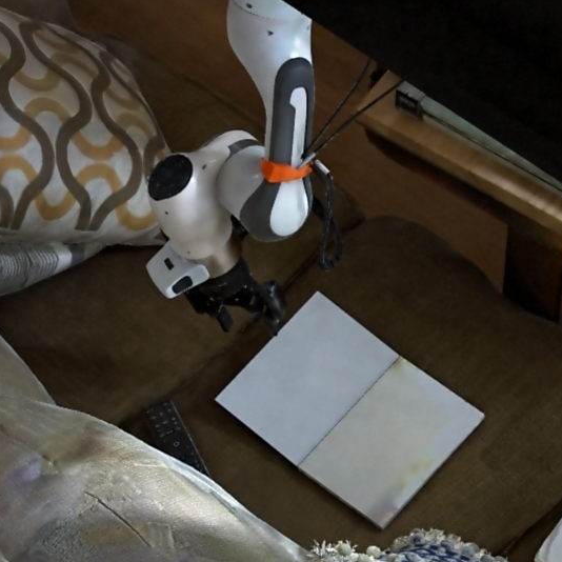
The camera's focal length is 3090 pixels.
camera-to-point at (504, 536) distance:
431cm
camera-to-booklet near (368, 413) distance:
438cm
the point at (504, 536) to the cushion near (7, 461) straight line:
78cm
